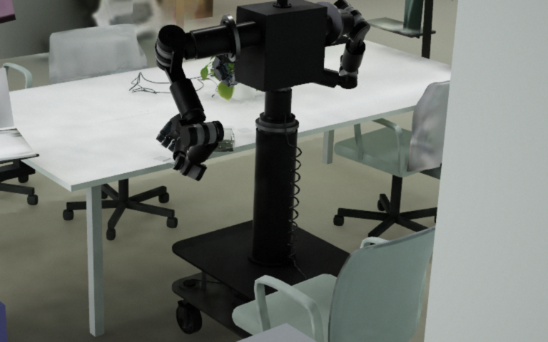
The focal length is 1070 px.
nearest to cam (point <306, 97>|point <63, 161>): point <63, 161>
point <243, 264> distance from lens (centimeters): 414
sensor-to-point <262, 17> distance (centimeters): 372
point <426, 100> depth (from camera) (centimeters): 489
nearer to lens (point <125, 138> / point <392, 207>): point <125, 138>
